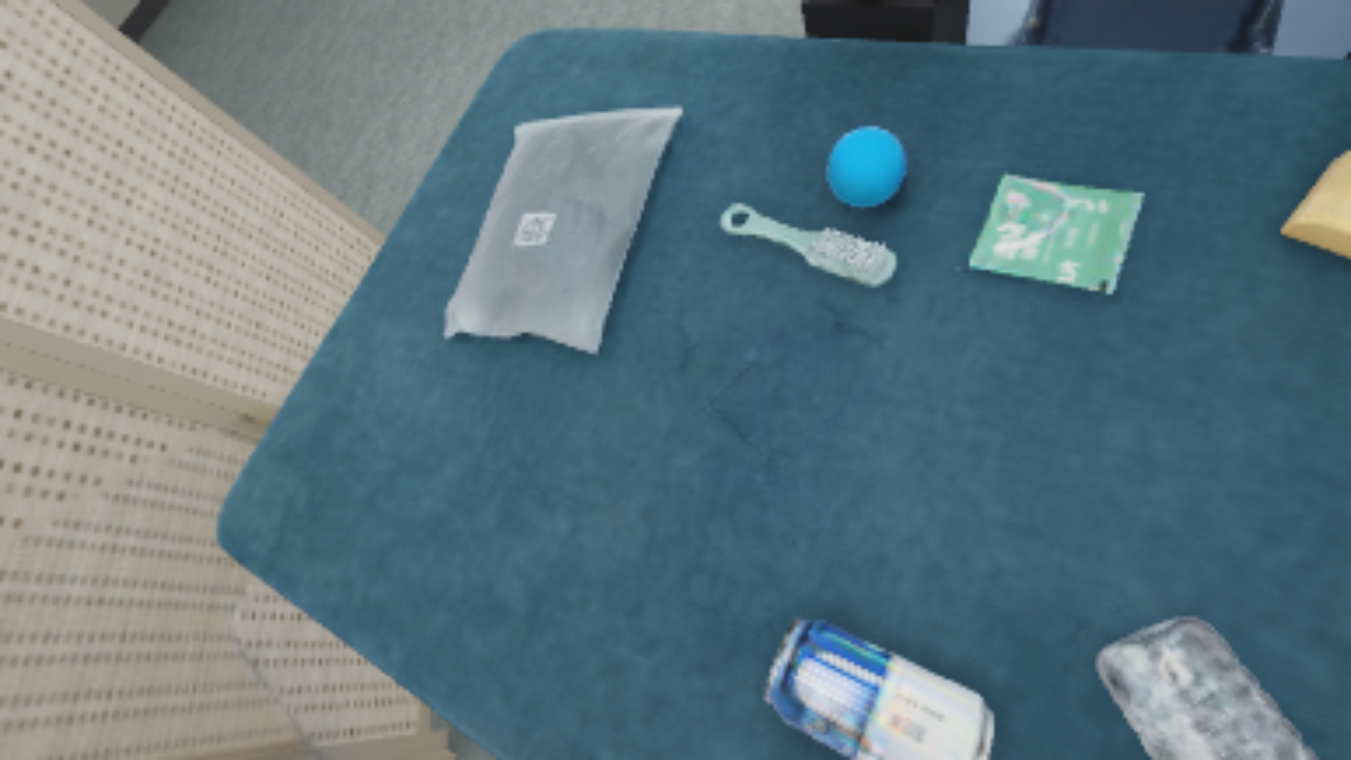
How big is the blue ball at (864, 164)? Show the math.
Real size ≈ 6.0 cm
Opposite edges: (840, 140), (892, 192)
Size in the image = √((892 − 840)² + (192 − 140)²) = 74 px
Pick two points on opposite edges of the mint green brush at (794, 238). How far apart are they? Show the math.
Real size ≈ 16.9 cm
Opposite edges: (721, 214), (892, 271)
Size in the image = √((892 − 721)² + (271 − 214)²) = 180 px
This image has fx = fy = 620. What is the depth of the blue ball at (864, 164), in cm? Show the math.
Distance from the camera = focal length × real size / size in the image = 620 × 6.0 / 74 = 50.3 cm
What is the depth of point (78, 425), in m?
0.781
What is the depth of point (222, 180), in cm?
105.4
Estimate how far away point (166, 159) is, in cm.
96.9
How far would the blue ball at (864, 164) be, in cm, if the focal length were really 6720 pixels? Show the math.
Distance from the camera = focal length × real size / size in the image = 6720 × 6.0 / 74 = 544.9 cm
